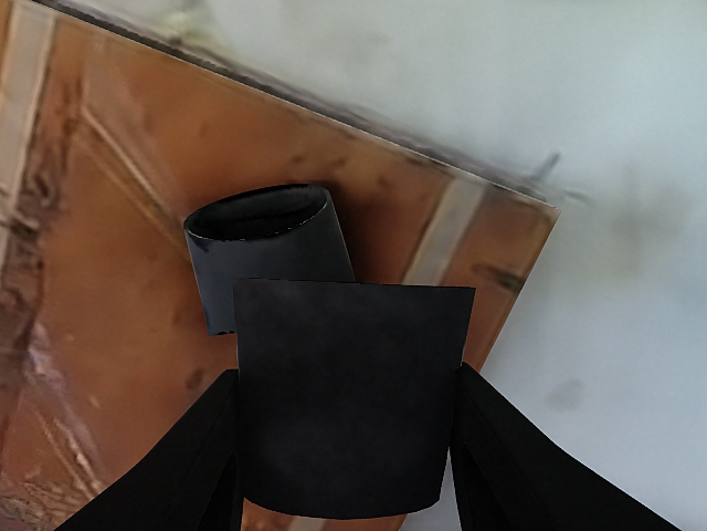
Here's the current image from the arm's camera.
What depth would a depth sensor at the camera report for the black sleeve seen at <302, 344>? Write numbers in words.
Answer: Ninety-nine millimetres
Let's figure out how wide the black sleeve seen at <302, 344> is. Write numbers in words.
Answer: Thirty-eight millimetres
